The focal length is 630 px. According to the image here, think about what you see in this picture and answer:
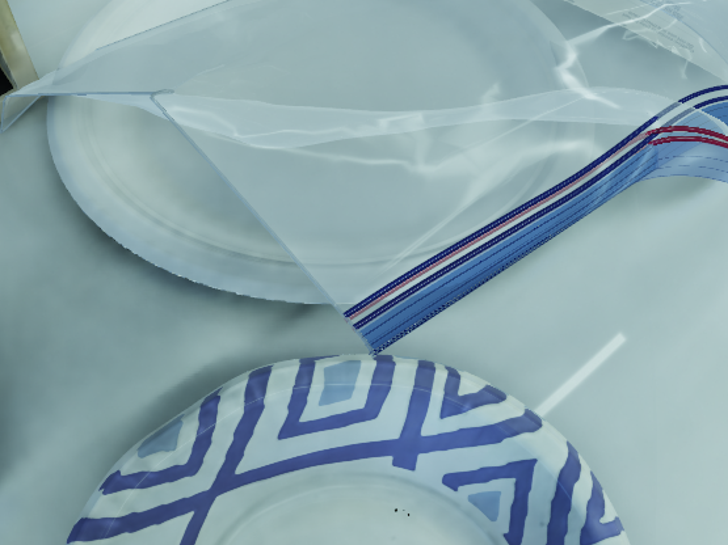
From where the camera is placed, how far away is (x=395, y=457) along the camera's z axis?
17.8 centimetres

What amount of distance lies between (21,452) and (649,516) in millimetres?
209

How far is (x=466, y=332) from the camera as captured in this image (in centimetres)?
21.4

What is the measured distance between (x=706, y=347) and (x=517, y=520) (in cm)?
11.2

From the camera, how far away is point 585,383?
208 millimetres

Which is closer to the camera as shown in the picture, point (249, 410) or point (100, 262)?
point (249, 410)

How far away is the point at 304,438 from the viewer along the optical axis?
17.1 centimetres

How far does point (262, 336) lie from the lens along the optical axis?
20.8 cm

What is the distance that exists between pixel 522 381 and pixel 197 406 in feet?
0.36

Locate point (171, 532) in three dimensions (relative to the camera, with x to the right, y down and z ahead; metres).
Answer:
(-0.051, 0.070, 0.154)

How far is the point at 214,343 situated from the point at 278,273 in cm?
3.4

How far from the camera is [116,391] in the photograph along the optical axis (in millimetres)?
193

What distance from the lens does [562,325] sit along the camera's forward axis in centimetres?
21.9

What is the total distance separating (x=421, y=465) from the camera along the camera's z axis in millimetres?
177

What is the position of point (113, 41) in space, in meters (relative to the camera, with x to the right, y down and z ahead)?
(-0.112, -0.110, 0.264)

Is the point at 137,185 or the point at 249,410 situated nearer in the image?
the point at 249,410

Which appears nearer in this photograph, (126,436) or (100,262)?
(126,436)

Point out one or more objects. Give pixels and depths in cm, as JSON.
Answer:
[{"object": "clear zip bag", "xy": [395, 100], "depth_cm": 16.1}]
